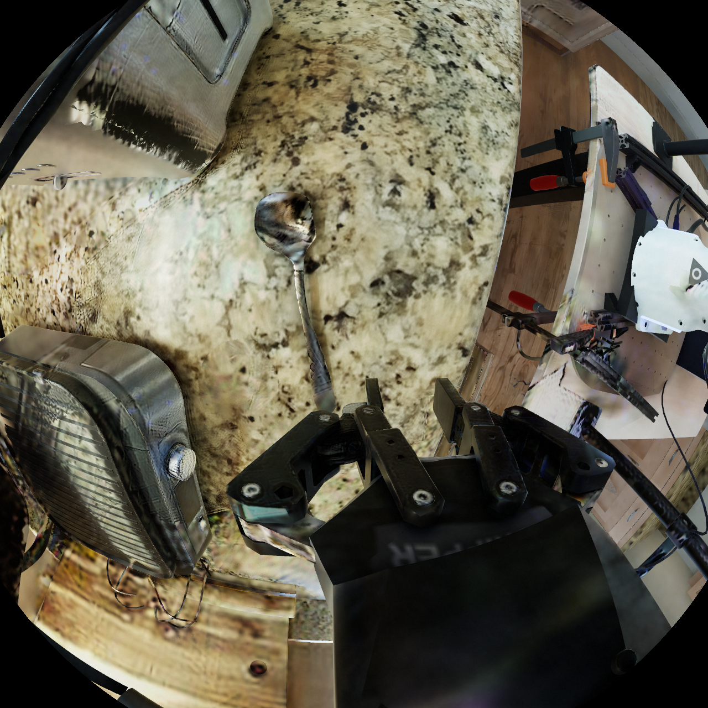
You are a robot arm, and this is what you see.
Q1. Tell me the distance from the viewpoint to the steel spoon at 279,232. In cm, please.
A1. 19.5

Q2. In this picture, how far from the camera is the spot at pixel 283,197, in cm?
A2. 17.6

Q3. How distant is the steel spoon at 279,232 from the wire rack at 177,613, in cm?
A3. 50.8

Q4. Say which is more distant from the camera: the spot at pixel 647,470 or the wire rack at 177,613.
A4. spot at pixel 647,470

